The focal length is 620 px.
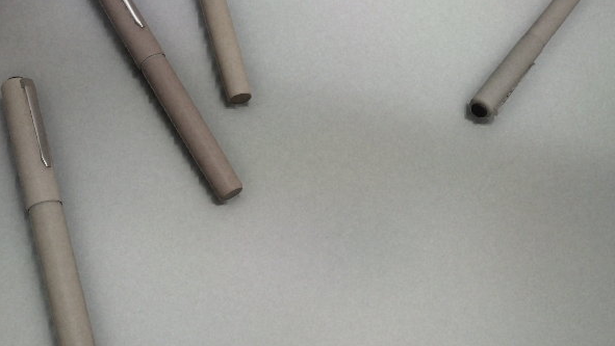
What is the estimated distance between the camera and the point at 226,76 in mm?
299

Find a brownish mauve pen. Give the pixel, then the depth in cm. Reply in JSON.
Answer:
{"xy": [161, 83], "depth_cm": 28.7}

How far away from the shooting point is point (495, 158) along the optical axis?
1.067 feet

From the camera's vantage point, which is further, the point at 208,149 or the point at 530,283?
the point at 530,283

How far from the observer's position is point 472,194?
314 mm

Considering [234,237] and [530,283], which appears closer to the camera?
[234,237]

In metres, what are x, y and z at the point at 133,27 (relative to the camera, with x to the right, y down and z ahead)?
(-0.083, -0.069, 0.294)

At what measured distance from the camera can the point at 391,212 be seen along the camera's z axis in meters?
0.300

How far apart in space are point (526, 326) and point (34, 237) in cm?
22.3

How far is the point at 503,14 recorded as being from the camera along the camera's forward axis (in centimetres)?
36.7

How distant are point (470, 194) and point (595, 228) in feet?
0.230

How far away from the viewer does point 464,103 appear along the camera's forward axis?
33.5 cm

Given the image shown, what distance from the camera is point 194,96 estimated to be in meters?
0.304

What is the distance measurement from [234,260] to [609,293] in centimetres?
18.7

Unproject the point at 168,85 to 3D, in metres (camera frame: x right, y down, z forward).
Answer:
(-0.065, -0.041, 0.287)

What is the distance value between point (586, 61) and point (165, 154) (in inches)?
9.91

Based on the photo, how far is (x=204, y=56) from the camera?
0.314 meters

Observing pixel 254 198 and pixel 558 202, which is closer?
pixel 254 198

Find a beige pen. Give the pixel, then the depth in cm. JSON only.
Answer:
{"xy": [232, 84], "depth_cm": 29.7}
